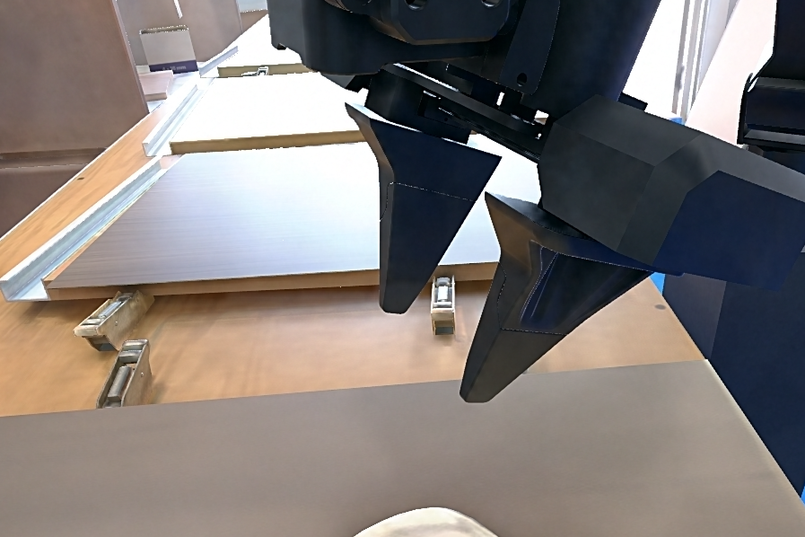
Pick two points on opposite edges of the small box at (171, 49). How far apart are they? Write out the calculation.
True size ≈ 12.2 cm
Opposite edges: (145, 53), (192, 47)
Apparent size = √((192 − 145)² + (53 − 47)²) = 47 px
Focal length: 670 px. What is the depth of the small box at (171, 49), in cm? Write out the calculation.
Depth = focal length × true size ÷ apparent size = 670 × 12.2 ÷ 47 = 173.9 cm
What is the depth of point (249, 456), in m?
0.342
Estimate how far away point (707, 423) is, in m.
0.351
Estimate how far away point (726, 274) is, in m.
0.152
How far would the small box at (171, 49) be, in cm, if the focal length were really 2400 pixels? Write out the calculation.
Depth = focal length × true size ÷ apparent size = 2400 × 12.2 ÷ 47 = 623.0 cm
